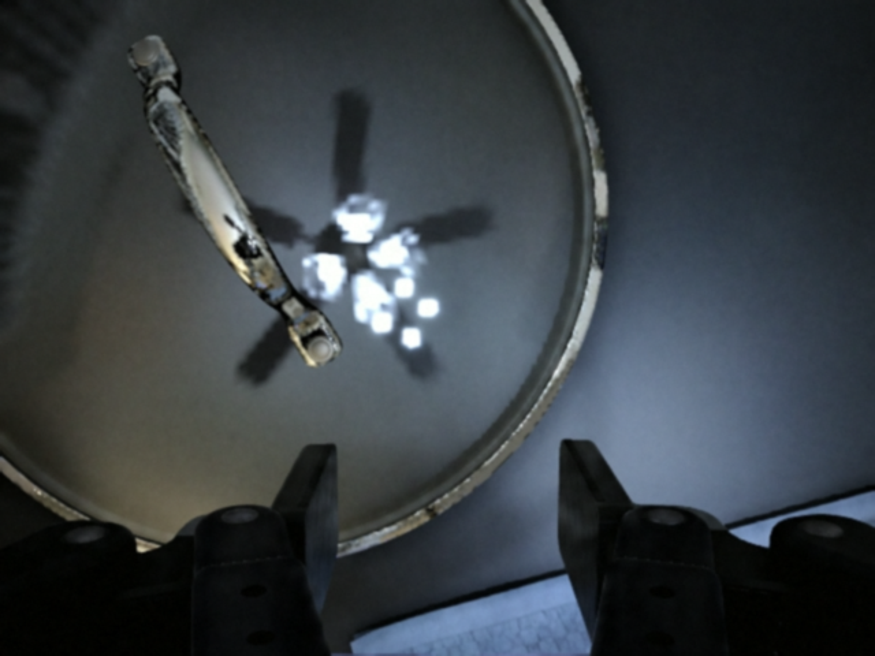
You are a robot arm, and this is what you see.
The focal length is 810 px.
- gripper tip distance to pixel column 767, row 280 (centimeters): 20
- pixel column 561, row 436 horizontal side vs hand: right
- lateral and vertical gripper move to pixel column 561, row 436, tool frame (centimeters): right: 4 / down: 3
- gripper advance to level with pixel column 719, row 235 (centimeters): 15
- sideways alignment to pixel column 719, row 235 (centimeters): right: 10
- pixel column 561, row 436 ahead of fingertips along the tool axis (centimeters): 14
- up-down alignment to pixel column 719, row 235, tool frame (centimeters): up: 4
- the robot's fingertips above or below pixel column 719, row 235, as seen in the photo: below
